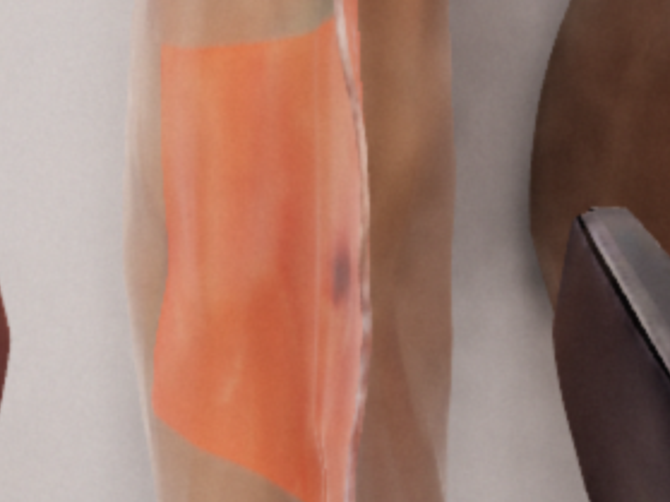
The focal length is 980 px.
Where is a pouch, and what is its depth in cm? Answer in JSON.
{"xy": [337, 330], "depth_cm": 11.4}
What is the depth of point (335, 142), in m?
0.116
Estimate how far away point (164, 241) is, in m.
0.161
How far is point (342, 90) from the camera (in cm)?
11.1
